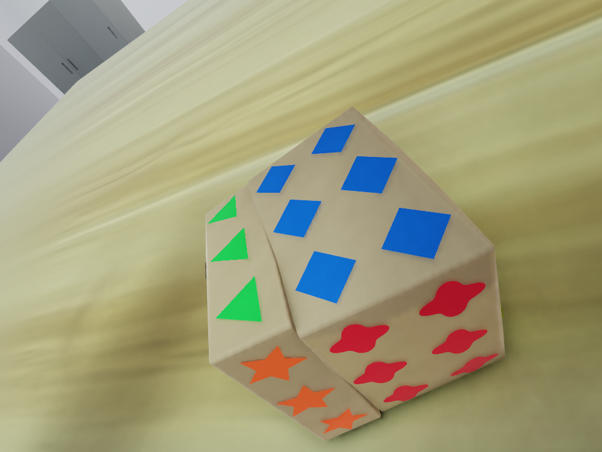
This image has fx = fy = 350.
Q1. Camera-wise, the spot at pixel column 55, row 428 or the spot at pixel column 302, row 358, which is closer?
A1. the spot at pixel column 302, row 358

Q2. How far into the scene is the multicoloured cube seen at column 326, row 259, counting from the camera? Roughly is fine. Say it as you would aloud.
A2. three inches

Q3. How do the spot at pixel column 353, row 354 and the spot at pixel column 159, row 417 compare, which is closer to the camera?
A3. the spot at pixel column 353, row 354

